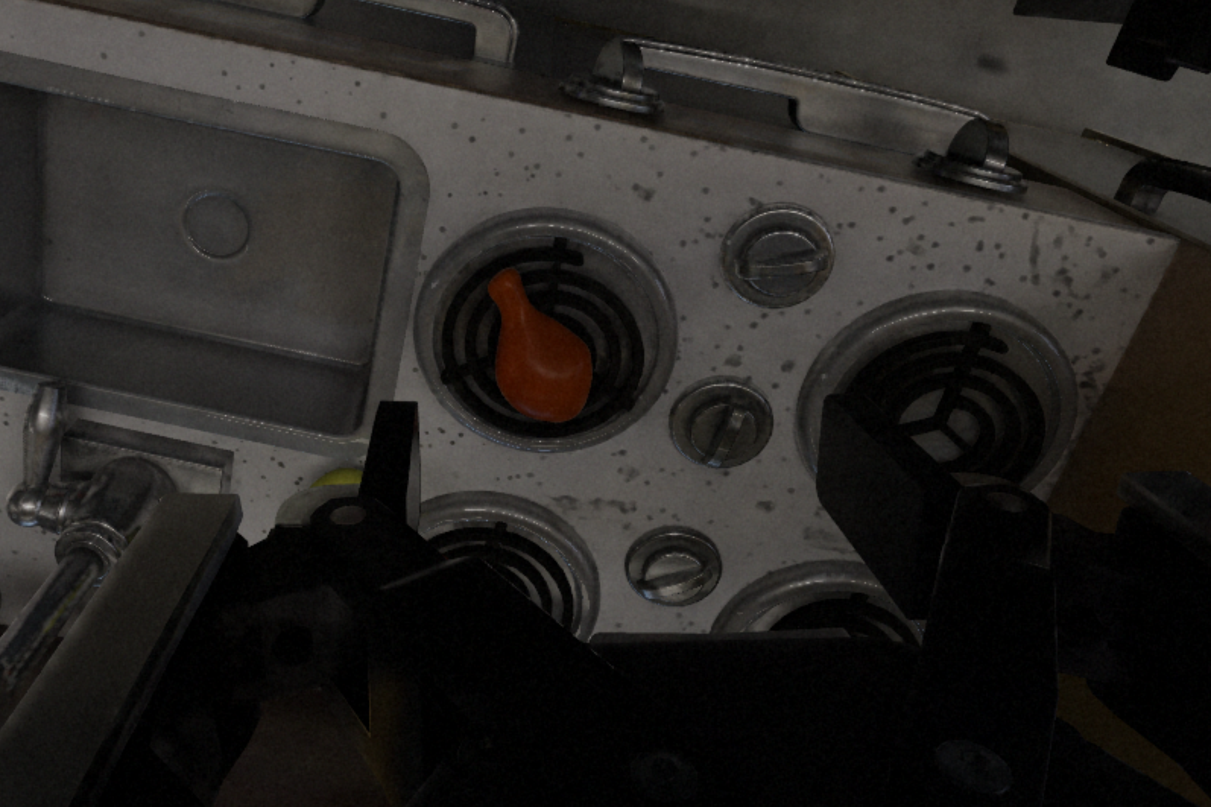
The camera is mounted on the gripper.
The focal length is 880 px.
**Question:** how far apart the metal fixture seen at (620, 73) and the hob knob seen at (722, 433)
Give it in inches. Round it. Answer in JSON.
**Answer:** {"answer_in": 7}

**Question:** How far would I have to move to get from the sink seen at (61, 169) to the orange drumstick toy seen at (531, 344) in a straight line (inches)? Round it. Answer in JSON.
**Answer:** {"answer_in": 12}

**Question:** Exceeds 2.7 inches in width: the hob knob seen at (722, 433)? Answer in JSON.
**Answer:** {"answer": false}

